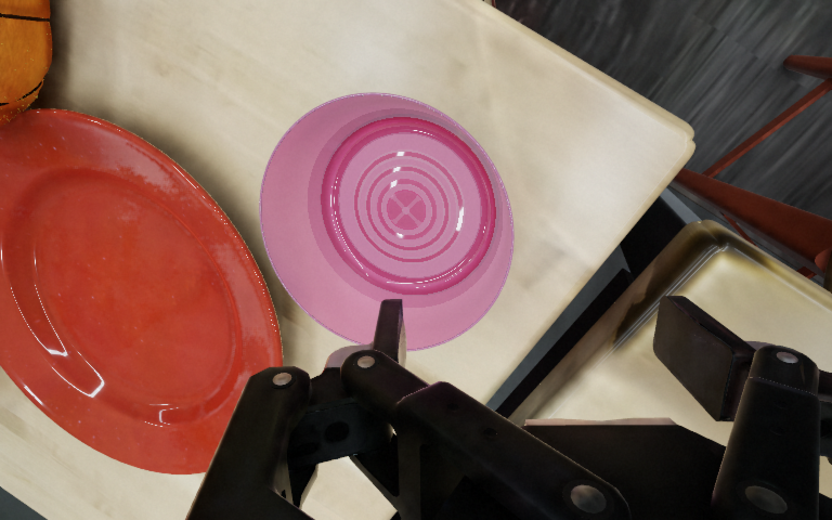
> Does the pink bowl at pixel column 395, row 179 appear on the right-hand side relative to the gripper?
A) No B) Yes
A
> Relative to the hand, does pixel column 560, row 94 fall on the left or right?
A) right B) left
A
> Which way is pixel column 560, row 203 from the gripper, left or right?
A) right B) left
A
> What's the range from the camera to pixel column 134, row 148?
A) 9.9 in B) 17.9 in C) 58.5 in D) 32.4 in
A
